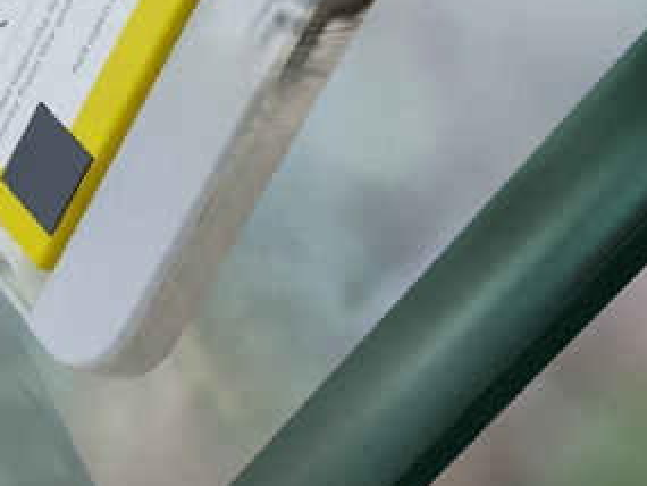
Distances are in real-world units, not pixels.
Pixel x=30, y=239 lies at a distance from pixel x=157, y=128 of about 22 millimetres.
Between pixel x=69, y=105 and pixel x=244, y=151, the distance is 26 millimetres.
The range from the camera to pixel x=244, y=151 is 173 millimetres.
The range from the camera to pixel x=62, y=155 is 187 millimetres.
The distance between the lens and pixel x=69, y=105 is 188 millimetres.
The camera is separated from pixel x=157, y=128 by 179 millimetres.
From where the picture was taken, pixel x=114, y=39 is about 184 millimetres away.
